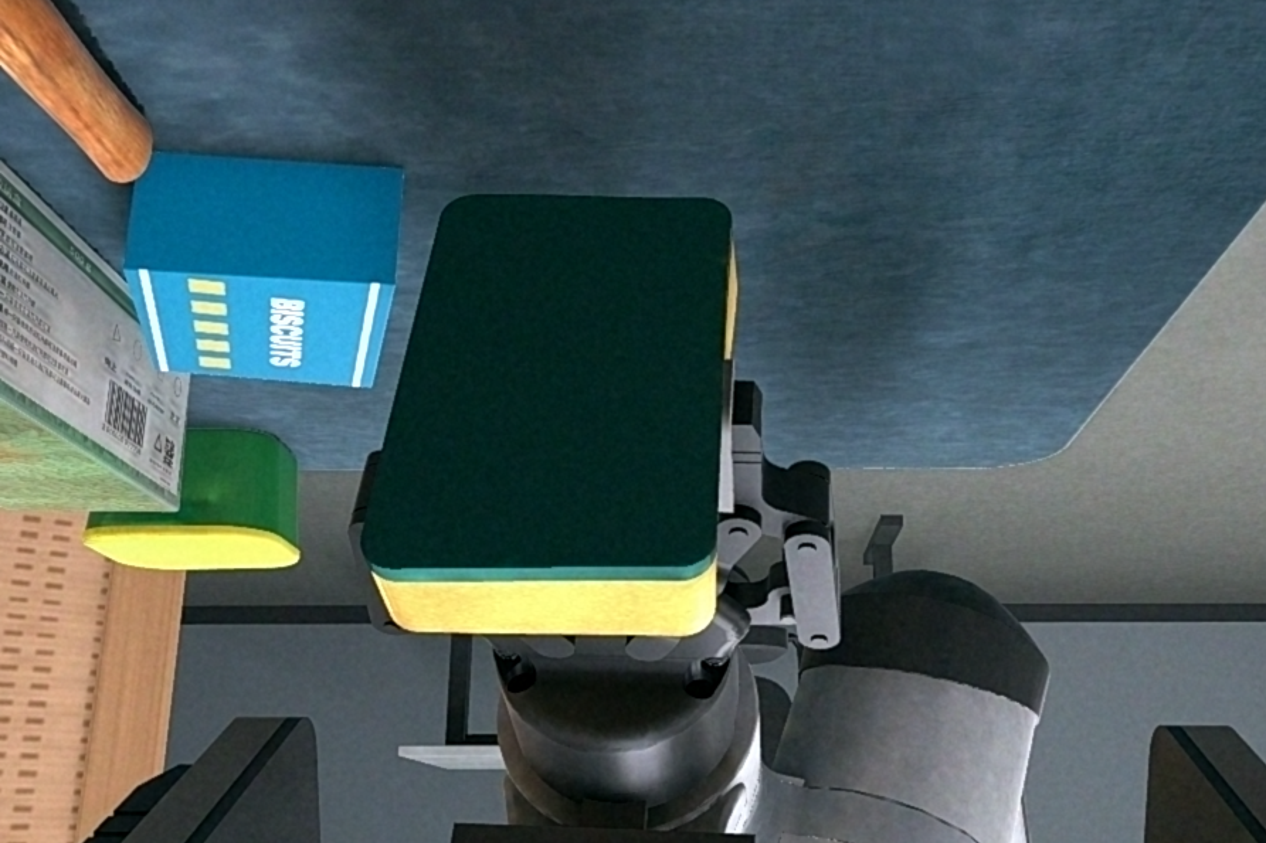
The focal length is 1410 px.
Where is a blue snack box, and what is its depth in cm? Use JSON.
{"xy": [250, 279], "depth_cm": 56.7}
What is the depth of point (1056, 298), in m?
0.73
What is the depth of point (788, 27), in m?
0.49
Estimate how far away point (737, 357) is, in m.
0.82
